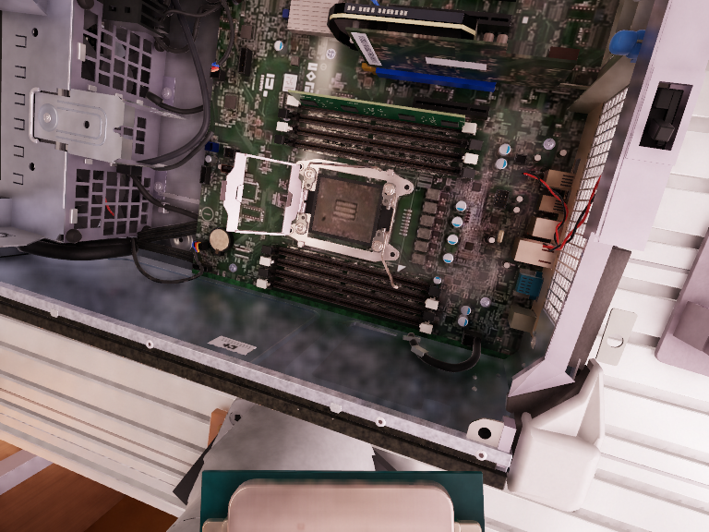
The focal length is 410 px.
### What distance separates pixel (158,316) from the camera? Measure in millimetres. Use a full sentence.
The camera sees pixel (158,316) at a depth of 286 millimeters.

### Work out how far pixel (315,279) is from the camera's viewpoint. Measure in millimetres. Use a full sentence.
Along the camera's viewing axis, pixel (315,279) is 356 millimeters out.

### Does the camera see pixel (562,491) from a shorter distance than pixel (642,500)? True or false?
true

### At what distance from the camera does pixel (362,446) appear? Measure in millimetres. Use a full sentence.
Judging by eye, pixel (362,446) is 365 millimeters from the camera.

